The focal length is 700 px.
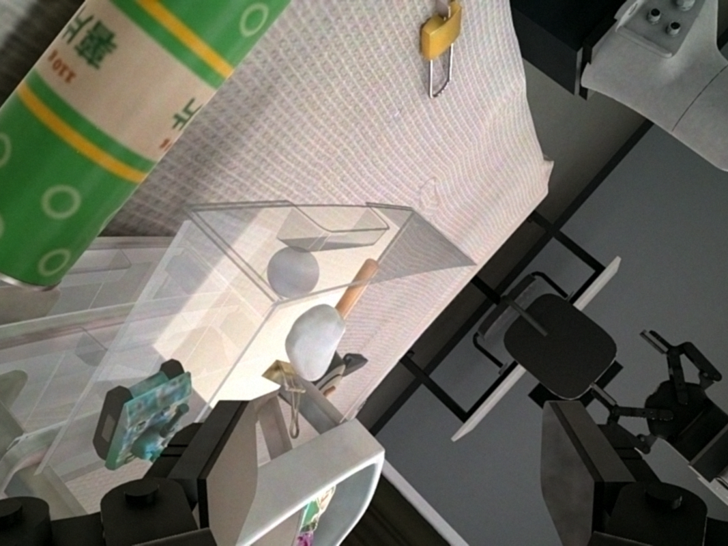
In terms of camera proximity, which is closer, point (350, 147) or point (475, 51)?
point (350, 147)

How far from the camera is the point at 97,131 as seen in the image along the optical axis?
0.971ft

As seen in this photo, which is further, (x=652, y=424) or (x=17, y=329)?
(x=652, y=424)

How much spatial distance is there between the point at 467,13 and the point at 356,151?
0.492ft

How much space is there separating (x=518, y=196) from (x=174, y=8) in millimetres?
983

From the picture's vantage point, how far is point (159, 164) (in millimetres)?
437

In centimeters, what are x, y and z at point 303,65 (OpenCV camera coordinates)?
(-4.1, -14.0, 47.4)

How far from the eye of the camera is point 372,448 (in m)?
0.43

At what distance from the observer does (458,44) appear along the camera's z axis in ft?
2.06

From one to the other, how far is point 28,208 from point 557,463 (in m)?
0.25

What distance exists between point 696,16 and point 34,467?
35.91 inches

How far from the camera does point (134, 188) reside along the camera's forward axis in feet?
1.08

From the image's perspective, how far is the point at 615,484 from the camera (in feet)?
0.36

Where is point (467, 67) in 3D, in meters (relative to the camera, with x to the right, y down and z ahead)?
(0.100, -0.199, 0.680)

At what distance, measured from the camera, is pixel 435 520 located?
1.59m

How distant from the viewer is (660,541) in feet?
0.31

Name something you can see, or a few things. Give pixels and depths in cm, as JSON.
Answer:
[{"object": "green chip can", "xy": [75, 98], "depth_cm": 29.1}, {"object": "yellow fastener", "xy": [278, 375], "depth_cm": 42.0}, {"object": "yellow padlock", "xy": [442, 39], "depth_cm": 56.9}]

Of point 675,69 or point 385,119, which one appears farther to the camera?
point 675,69
